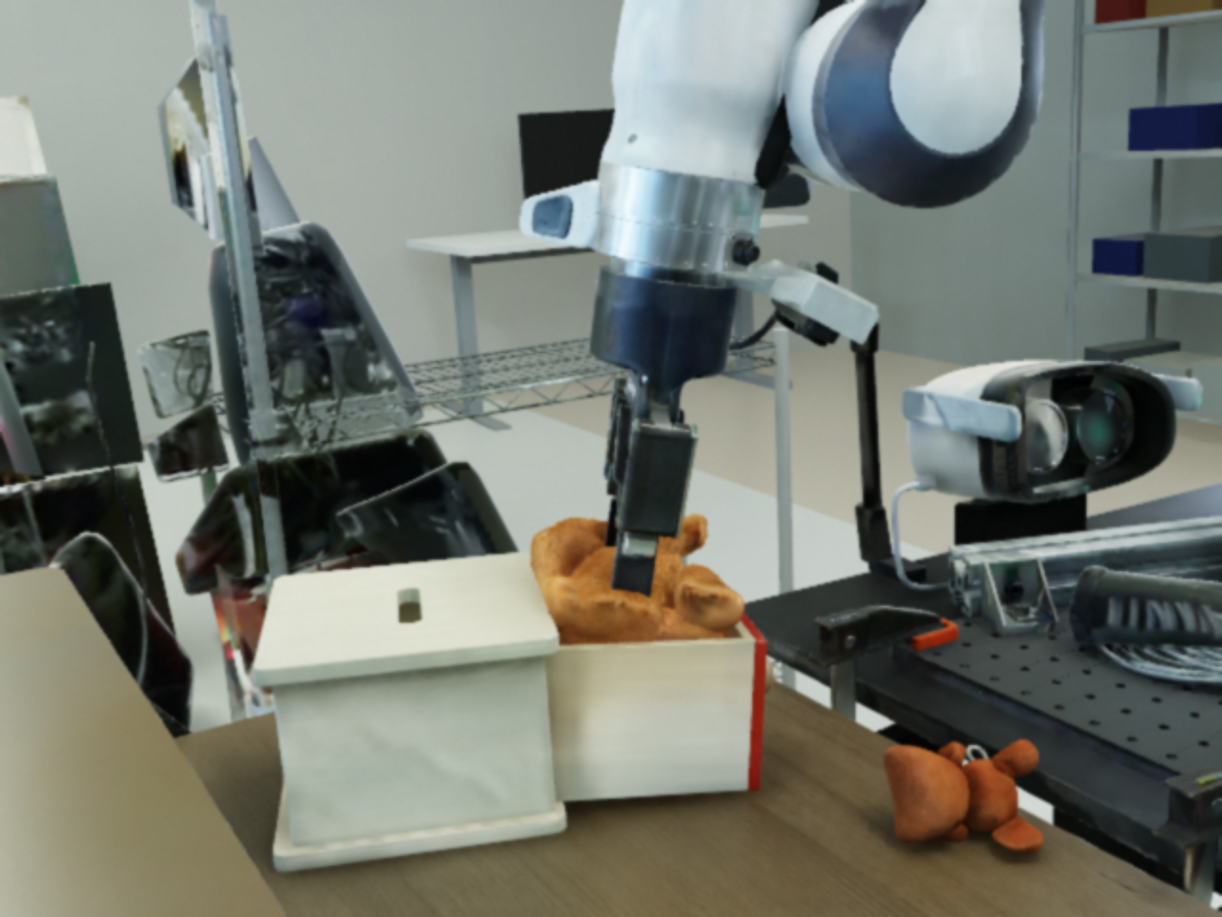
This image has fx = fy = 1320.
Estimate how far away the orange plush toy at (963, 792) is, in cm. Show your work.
Physical size ≈ 4.6 cm
Opposite edges: (962, 745), (965, 838)
Size in the image = sqrt((965 - 962)^2 + (838 - 745)^2) = 93 px
Depth = focal length * physical size / size in the image = 1320 * 4.6 / 93 = 65.3 cm
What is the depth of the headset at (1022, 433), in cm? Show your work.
Physical size ≈ 11.1 cm
Opposite edges: (983, 365), (1059, 498)
Size in the image = sqrt((1059 - 983)^2 + (498 - 365)^2) = 153 px
Depth = focal length * physical size / size in the image = 1320 * 11.1 / 153 = 95.8 cm
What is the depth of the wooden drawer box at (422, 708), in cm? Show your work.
Physical size ≈ 13.6 cm
Opposite edges: (277, 724), (547, 695)
Size in the image = sqrt((547 - 277)^2 + (724 - 695)^2) = 272 px
Depth = focal length * physical size / size in the image = 1320 * 13.6 / 272 = 66.0 cm
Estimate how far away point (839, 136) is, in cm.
59.5
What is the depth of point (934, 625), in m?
0.858
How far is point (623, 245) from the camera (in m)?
0.666
